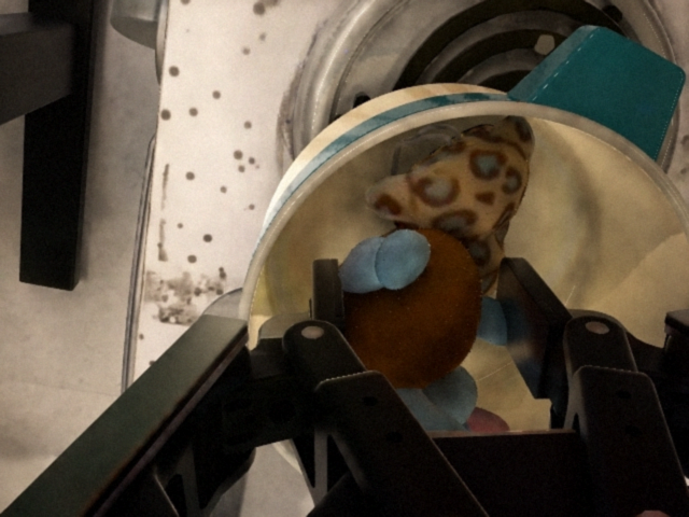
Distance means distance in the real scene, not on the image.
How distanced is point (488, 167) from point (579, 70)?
0.04 metres

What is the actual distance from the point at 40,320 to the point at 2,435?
0.22 meters

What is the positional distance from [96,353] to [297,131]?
30.93 inches

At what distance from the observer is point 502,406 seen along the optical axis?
0.22 metres

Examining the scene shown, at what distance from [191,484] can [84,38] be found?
701 mm

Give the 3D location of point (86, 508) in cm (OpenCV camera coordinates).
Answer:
(-3.2, 3.1, 7.6)

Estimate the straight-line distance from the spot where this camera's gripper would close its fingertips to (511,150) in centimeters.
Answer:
4.5

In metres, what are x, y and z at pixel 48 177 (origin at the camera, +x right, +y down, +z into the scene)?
(-0.361, -0.099, 0.745)

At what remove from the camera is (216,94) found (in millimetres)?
206

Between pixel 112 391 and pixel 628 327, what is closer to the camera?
pixel 628 327

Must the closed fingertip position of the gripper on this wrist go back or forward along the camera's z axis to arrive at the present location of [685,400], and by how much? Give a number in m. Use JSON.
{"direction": "back", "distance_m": 0.052}

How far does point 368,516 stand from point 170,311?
6.72 inches

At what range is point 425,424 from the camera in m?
0.15

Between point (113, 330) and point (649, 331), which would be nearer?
point (649, 331)

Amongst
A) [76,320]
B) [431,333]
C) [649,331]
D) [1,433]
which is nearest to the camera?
[431,333]

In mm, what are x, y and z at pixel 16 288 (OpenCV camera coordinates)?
(-451, 41, 840)

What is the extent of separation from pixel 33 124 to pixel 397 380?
705mm

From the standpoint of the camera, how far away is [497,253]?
17.9cm

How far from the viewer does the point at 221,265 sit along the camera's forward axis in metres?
0.23

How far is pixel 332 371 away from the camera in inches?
4.33

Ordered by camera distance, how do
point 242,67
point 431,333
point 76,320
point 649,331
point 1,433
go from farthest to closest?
1. point 1,433
2. point 76,320
3. point 242,67
4. point 649,331
5. point 431,333

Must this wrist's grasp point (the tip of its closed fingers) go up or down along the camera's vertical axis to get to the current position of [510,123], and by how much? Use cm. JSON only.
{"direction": "up", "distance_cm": 4.4}

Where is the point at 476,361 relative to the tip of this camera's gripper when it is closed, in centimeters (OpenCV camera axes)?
(2.9, 3.2, 5.8)

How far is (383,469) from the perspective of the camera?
8.2 cm

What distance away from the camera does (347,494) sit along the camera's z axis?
8.7 cm

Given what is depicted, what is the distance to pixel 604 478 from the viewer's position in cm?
8.1

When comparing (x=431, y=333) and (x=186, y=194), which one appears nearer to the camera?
(x=431, y=333)
